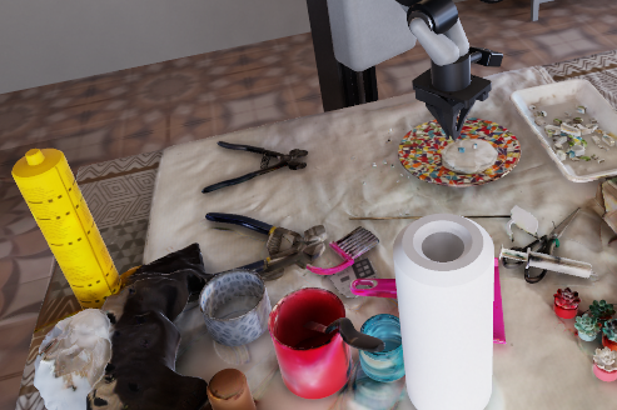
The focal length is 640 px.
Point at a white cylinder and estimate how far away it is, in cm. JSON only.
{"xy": [459, 315], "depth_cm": 60.5}
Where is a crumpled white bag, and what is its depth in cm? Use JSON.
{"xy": [79, 339], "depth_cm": 74.6}
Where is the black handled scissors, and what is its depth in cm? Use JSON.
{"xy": [563, 225], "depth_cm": 92.9}
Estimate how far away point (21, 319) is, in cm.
195.0
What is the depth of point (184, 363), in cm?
80.4
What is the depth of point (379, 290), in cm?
82.9
